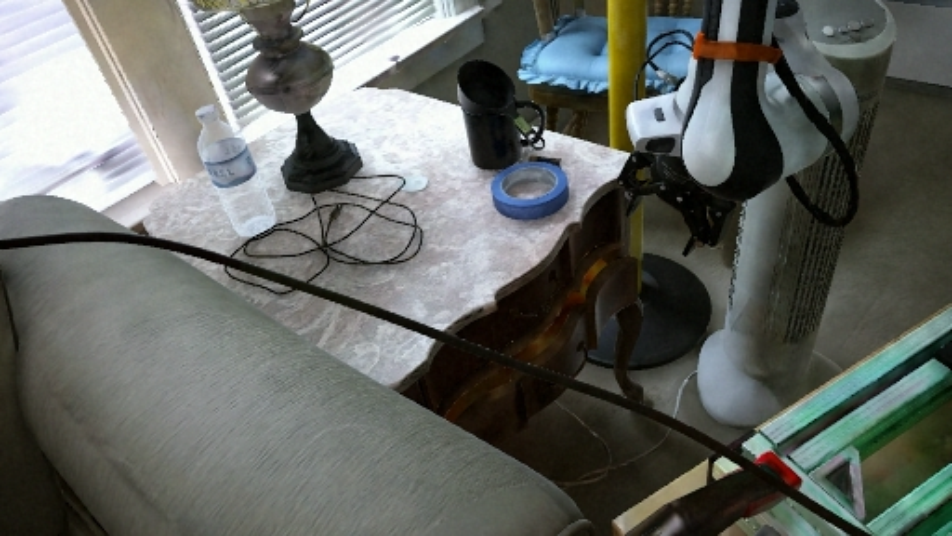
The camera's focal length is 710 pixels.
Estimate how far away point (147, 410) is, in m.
0.636
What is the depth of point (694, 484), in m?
0.480
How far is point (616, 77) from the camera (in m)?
1.205
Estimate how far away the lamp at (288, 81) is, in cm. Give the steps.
Real span ≈ 12.3 cm
Edge pixels: (256, 98), (332, 59)
Span in pixels = sqrt((332 - 256)^2 + (98 - 59)^2) = 85 px
Distance = focal length * real span / span in pixels = 710 * 12.3 / 85 = 102.7 cm
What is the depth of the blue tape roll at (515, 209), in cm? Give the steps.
Real span ≈ 10.9 cm
Edge pixels: (490, 190), (568, 190)
Span in pixels = 568 - 490 = 78 px
Distance = focal length * real span / span in pixels = 710 * 10.9 / 78 = 99.2 cm
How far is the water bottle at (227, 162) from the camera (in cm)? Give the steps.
Real span ≈ 17.0 cm
Edge pixels: (211, 123), (258, 232)
Span in pixels = sqrt((258 - 211)^2 + (232 - 123)^2) = 119 px
Distance = focal length * real span / span in pixels = 710 * 17.0 / 119 = 101.4 cm
